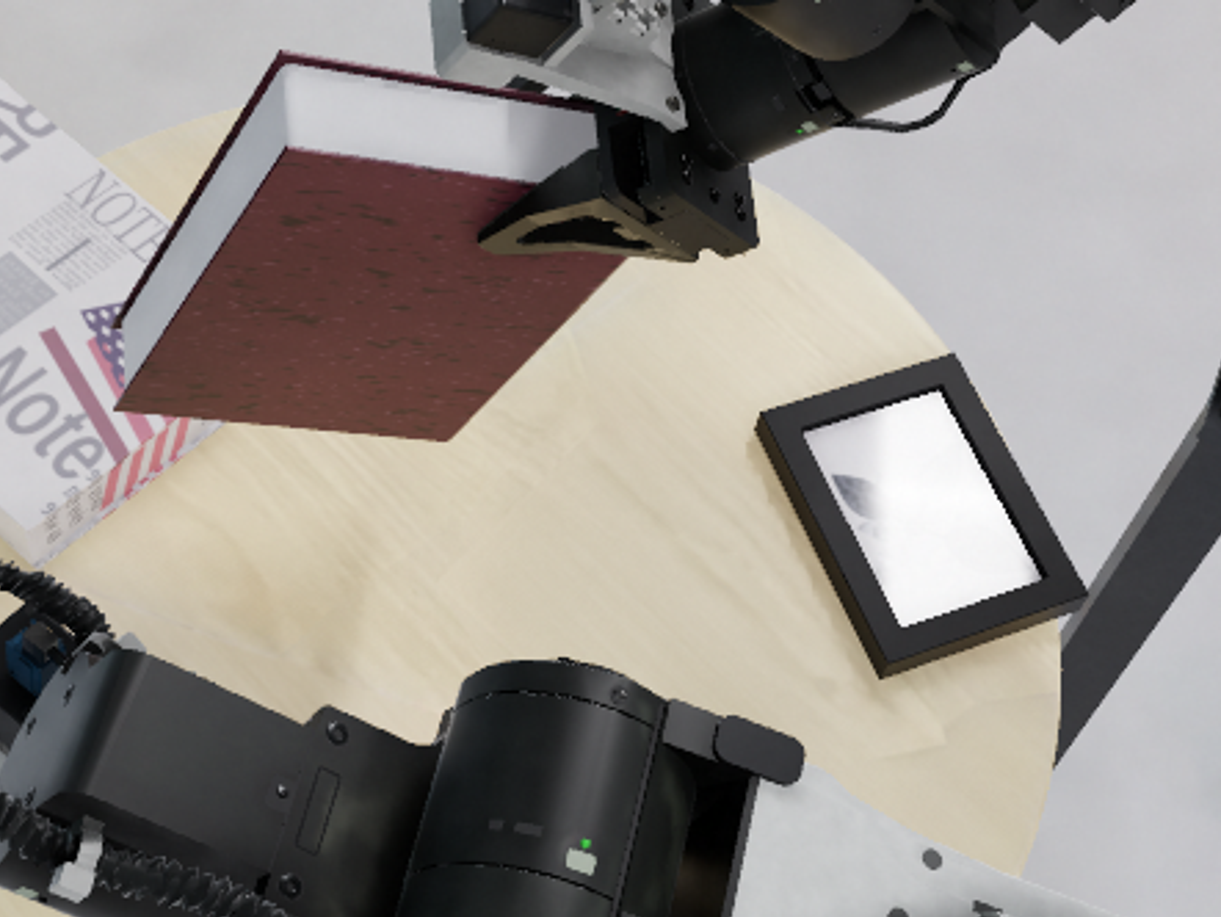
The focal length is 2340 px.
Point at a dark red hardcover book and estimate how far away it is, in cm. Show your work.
Location: (349, 219)
Edges: (171, 228), (618, 270)
Size in the image = sqrt((618 - 171)^2 + (270 - 228)^2) = 449 px
Physical size ≈ 18.0 cm
Depth = focal length * physical size / size in the image = 2340 * 18.0 / 449 = 93.8 cm
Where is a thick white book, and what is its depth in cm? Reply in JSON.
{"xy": [15, 388], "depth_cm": 110.5}
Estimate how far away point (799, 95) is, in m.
0.812
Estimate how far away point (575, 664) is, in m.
0.520
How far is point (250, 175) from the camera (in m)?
0.864
